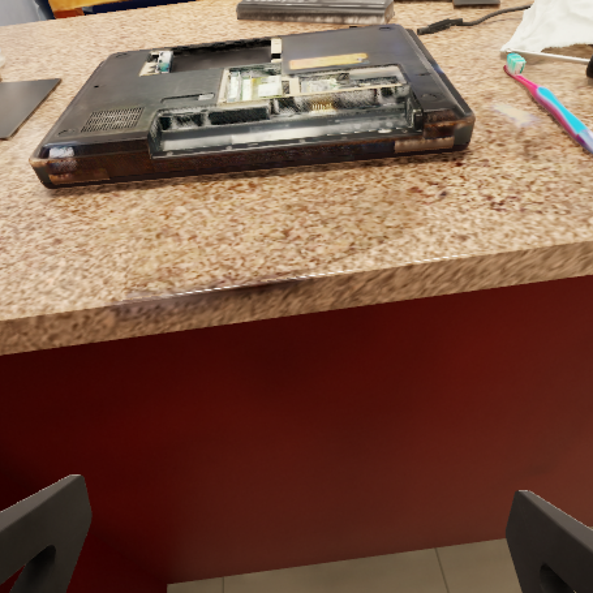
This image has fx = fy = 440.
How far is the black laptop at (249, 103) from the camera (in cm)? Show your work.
Physical span ≈ 32.6 cm
Edge pixels: (56, 122), (453, 85)
Apparent span = sqrt((453 - 56)^2 + (122 - 85)^2) = 399 px
Distance from the camera = focal length * physical span / apparent span = 440 * 32.6 / 399 = 35.9 cm
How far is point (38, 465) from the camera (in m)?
0.487
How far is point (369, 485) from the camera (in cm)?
63.7
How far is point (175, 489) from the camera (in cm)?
57.5
